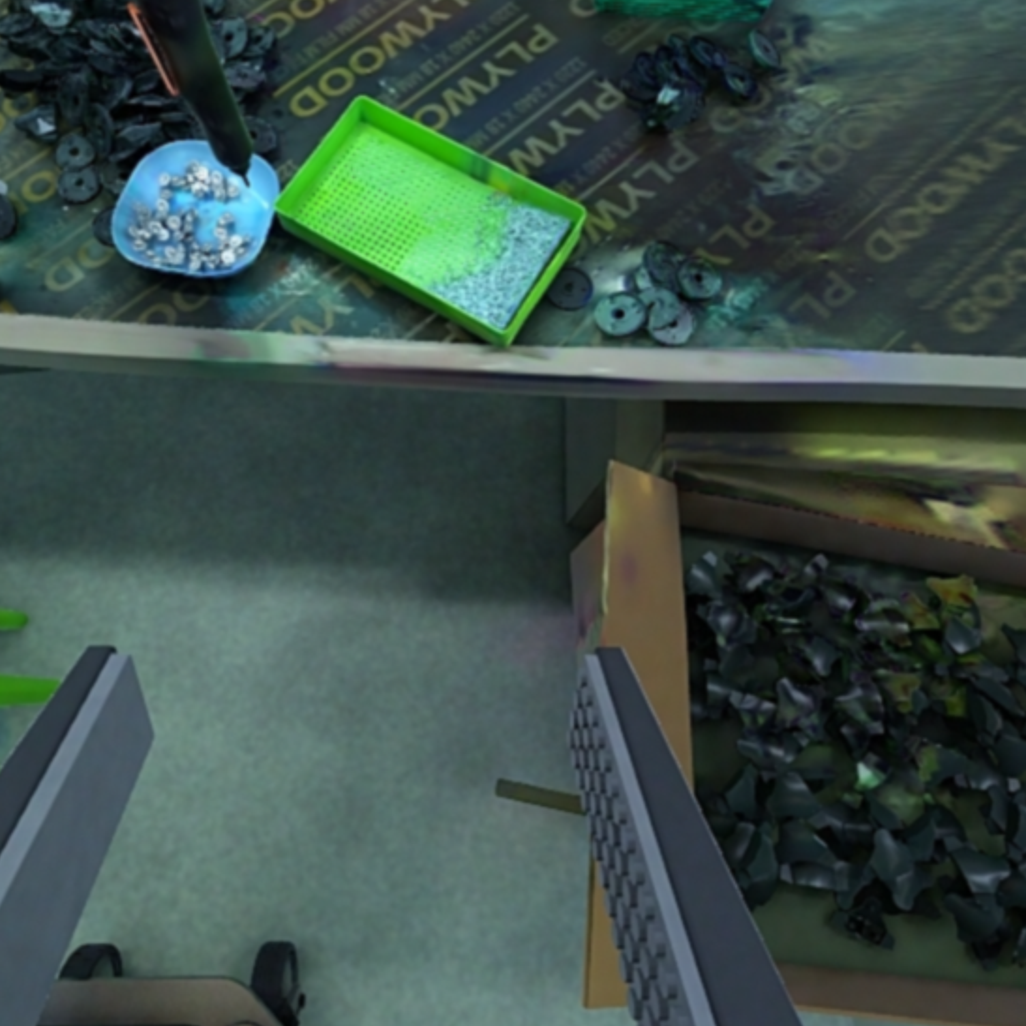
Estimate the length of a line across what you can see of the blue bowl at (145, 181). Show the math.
Actual size ≈ 13.6 cm
Edges: (123, 190), (267, 229)
Size in pixels = sqrt((267 - 123)^2 + (229 - 190)^2) = 149 px
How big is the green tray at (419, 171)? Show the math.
Actual size ≈ 25.6 cm
Edges: (313, 152), (551, 283)
Size in pixels = sqrt((551 - 313)^2 + (283 - 152)^2) = 272 px
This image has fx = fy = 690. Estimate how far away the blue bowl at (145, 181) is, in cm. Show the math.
Depth = focal length * actual size / size in pixels = 690 * 13.6 / 149 = 63.0 cm
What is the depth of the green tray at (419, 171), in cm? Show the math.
Depth = focal length * actual size / size in pixels = 690 * 25.6 / 272 = 64.9 cm
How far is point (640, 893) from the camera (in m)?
0.08
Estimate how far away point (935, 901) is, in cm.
68.9
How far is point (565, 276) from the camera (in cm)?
63.6
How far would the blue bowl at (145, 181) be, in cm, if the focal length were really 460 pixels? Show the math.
Depth = focal length * actual size / size in pixels = 460 * 13.6 / 149 = 42.0 cm
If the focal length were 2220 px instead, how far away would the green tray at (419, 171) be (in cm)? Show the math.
Depth = focal length * actual size / size in pixels = 2220 * 25.6 / 272 = 208.9 cm
